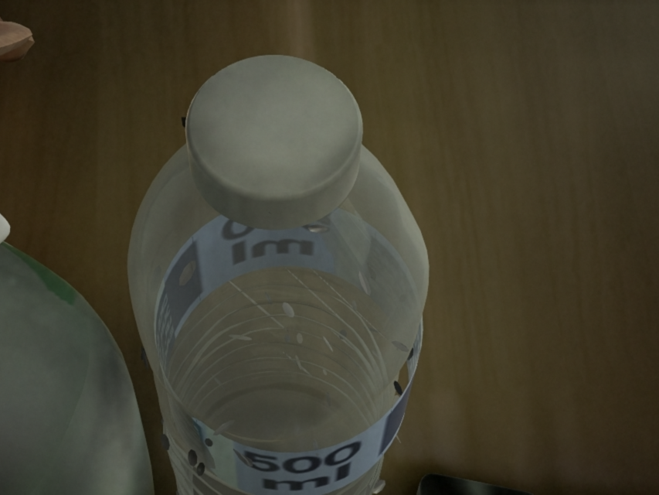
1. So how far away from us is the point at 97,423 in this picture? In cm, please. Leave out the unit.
27.1
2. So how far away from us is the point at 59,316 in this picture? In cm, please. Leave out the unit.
27.2
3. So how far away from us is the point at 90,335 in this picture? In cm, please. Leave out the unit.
27.5
